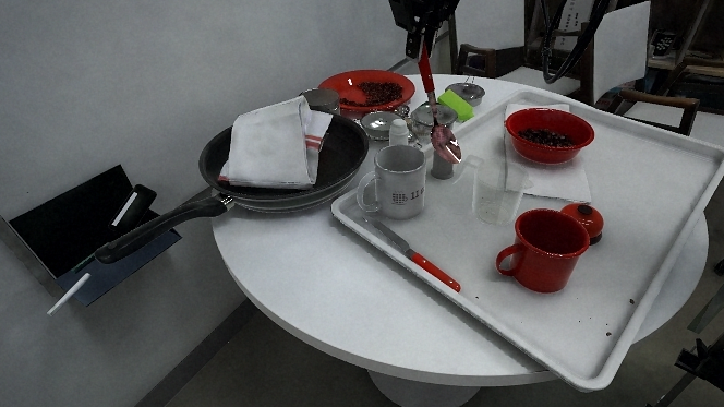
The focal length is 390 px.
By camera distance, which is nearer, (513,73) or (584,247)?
(584,247)

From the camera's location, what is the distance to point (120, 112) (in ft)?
2.610

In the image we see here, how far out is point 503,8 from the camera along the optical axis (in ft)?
6.316

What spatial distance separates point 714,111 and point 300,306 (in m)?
1.826

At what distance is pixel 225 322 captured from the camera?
4.152 ft

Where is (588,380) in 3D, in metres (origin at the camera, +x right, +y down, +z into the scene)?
(0.239, 0.186, 0.398)

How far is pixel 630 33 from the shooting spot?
152.8 centimetres

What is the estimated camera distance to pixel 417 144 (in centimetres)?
83.8

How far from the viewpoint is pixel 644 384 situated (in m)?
1.110

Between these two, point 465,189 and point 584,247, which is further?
point 465,189

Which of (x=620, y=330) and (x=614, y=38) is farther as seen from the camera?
(x=614, y=38)

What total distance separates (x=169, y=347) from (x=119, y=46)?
781 mm

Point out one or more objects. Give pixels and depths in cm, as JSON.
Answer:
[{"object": "spoon", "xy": [439, 134], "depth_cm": 54.6}, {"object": "clear measuring cup", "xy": [504, 181], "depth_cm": 63.5}, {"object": "white mug", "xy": [398, 163], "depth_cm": 66.5}, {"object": "white towel", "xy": [254, 160], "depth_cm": 71.8}, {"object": "red bowl", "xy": [542, 119], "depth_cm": 80.2}, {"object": "red mug", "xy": [545, 241], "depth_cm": 55.3}]

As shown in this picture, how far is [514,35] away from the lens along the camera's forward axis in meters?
1.983

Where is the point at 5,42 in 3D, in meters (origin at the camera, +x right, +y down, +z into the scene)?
(-0.542, -0.246, 0.625)

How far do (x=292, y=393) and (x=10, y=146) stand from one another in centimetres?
90.4

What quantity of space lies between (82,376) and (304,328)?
73.3cm

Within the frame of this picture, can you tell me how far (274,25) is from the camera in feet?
3.425
